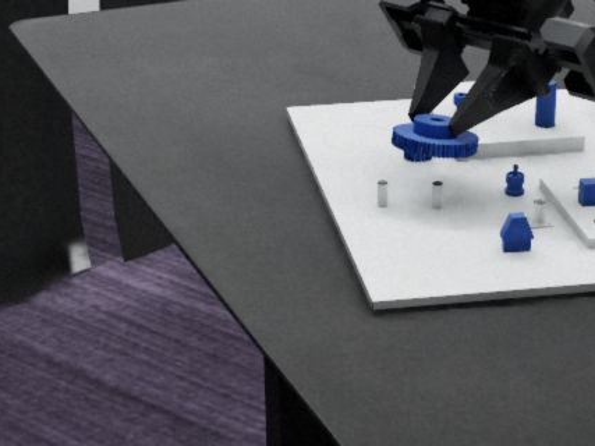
How far into the scene is the spot at <335, 22>, counting from the camera (cm)? Answer: It's about 161.1 centimetres away.
Could you estimate how far the large blue gear at <431, 131> is from the camera (cm)? Answer: Maybe 111.8 centimetres.
For this image, determine the depth of the spot at <439, 31>. [cm] Answer: That's 114.5 centimetres.
Find the distance between the blue block at <594, 191> and the short blue stepped cylinder at <513, 179>. [cm] Answer: Estimated: 6.6 centimetres.
The blue angular peg at <514, 234> to the large blue gear at <431, 131>, how far (cm)? Answer: Around 10.6 centimetres.
If you stretched a string from the spot at <172, 206> straight to the spot at <335, 22>, how long would it be (cm)? Answer: The distance is about 49.7 centimetres.
From where this photo was taken, how far away is the blue block at <594, 191> (cm)? Answer: About 111.5 centimetres.
